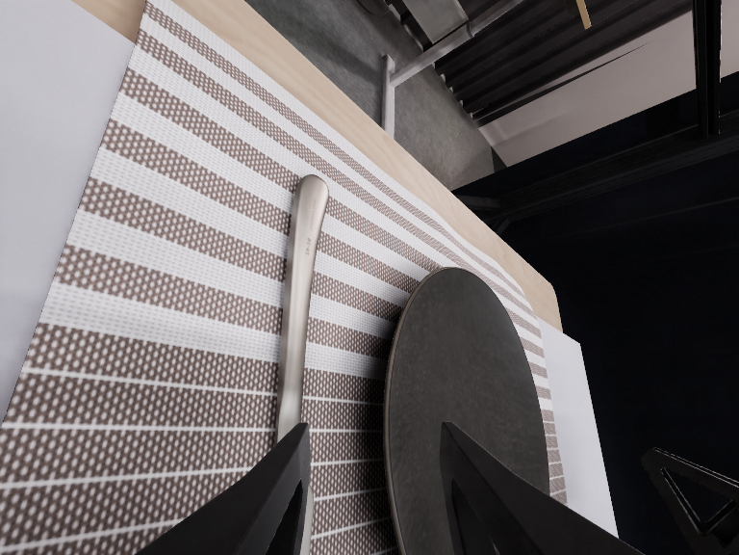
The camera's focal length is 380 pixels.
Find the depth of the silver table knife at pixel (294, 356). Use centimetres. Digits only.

15

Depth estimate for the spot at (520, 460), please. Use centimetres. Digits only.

28

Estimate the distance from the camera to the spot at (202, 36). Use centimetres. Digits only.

17

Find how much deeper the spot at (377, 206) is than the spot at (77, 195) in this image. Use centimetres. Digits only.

13

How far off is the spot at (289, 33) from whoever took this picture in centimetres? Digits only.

123

